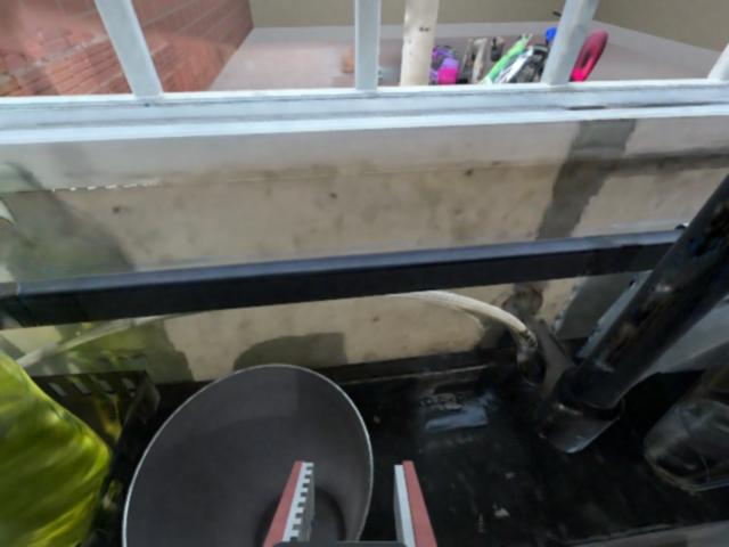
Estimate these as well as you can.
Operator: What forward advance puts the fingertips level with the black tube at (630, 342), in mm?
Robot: 35 mm.
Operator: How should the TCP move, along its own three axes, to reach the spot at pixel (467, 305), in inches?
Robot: 2.5 in right / 2.0 in up / 3.1 in forward.
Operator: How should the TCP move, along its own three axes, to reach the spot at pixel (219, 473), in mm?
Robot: 74 mm left / 35 mm down / 51 mm forward.
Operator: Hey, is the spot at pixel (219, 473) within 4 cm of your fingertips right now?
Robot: No.
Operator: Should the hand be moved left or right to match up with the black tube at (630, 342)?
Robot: Right.
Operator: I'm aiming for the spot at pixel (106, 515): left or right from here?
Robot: Left.
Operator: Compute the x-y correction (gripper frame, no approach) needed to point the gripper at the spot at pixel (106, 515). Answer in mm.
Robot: 118 mm left / 40 mm down.
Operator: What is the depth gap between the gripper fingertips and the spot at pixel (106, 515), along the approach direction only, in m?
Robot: 0.029 m.
